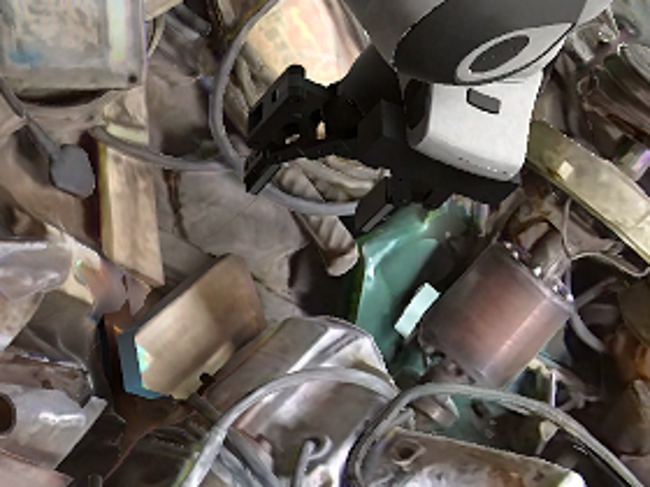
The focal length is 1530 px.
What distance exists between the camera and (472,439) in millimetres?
1194

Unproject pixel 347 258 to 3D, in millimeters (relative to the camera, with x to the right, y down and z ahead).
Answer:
(15, 10, 1082)

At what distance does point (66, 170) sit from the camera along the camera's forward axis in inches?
39.56

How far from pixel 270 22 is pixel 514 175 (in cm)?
29.6

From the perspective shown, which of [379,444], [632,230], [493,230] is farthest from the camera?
[493,230]

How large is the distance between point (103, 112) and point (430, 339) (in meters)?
0.28

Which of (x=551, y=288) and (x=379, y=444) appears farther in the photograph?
(x=551, y=288)

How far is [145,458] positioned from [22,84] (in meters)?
0.28

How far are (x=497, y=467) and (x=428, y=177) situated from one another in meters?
0.17

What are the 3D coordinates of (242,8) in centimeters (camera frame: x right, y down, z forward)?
(-5.9, -16.8, 108.3)

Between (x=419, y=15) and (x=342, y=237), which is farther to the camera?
(x=342, y=237)

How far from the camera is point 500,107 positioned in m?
0.84

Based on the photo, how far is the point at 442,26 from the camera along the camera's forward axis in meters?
0.71

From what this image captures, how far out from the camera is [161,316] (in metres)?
1.02

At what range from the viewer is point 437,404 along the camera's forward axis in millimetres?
1117

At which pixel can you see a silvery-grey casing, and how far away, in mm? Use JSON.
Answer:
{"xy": [277, 478], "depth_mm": 888}

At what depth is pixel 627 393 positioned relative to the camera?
3.896 feet

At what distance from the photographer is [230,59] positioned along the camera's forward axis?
1.06 metres
